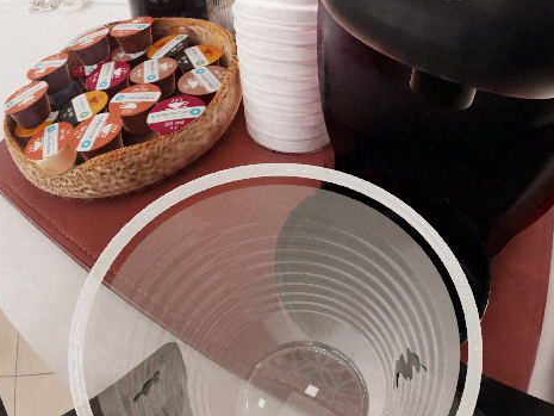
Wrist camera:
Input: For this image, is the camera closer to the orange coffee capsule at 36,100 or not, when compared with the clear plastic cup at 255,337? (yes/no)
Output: No
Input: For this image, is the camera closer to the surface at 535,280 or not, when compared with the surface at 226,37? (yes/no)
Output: Yes
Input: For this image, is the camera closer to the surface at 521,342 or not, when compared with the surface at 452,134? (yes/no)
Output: No
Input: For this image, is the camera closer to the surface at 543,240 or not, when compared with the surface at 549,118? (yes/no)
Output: No
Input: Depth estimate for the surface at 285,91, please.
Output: 23.3 cm
